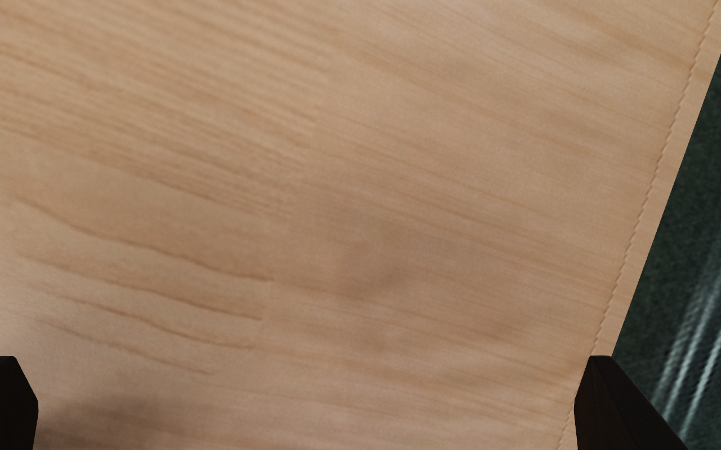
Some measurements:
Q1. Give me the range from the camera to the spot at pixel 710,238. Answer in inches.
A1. 42.1 in

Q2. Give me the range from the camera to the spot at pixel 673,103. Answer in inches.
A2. 11.1 in

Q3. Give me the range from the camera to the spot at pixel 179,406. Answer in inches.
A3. 9.3 in

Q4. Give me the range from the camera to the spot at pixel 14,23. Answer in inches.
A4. 8.1 in

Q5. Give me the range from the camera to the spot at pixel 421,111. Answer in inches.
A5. 9.8 in

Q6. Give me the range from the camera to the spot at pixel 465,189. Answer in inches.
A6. 10.2 in

